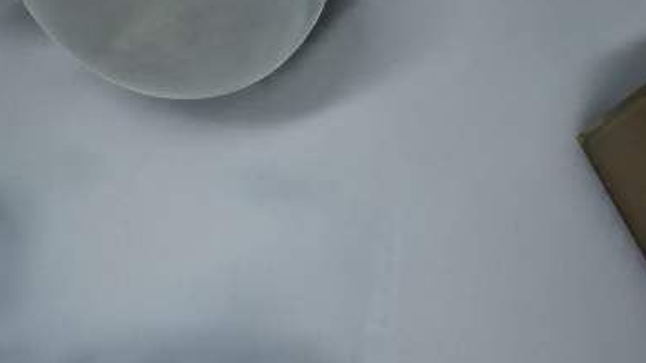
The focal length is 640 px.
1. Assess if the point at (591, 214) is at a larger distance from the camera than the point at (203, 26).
Yes.
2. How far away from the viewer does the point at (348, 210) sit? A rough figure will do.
26 cm.
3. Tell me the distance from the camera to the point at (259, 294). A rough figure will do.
25 cm.
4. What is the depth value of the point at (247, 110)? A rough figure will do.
27 cm.
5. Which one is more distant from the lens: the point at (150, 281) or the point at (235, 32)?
The point at (150, 281).
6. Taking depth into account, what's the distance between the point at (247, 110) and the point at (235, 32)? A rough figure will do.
6 cm.
